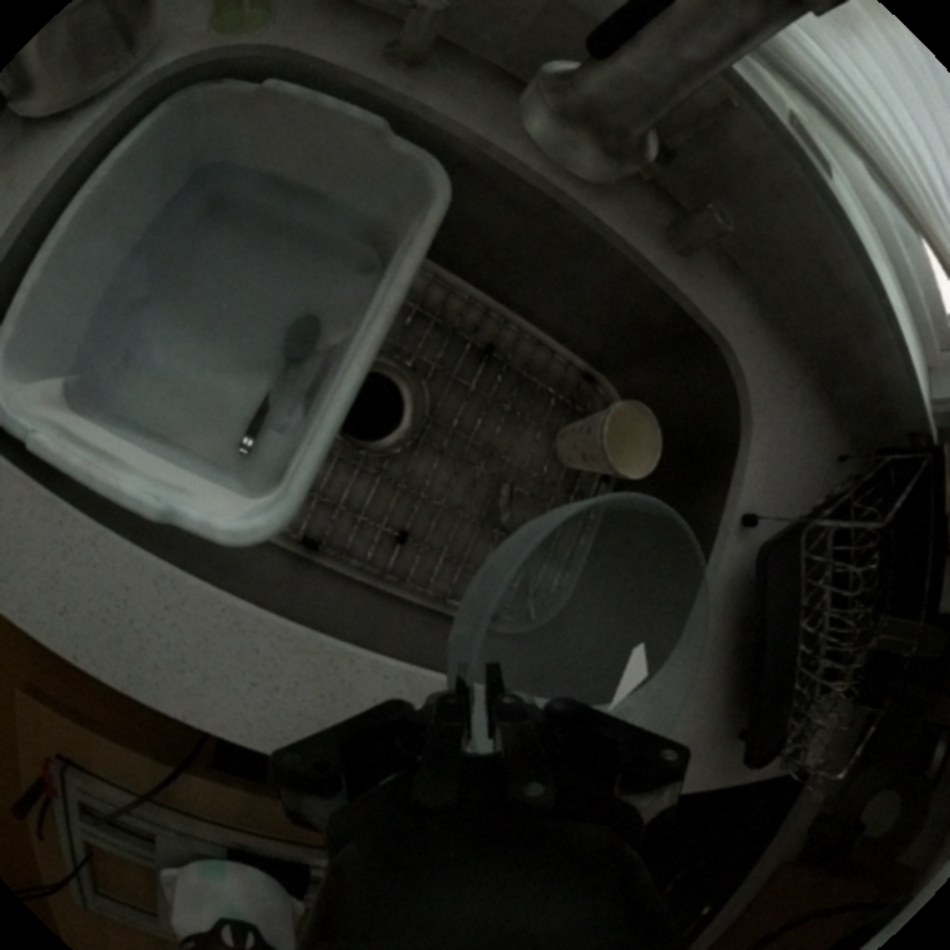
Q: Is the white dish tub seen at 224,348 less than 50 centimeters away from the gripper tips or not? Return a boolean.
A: true
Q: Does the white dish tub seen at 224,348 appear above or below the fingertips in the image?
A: above
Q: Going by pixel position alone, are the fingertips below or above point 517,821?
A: above
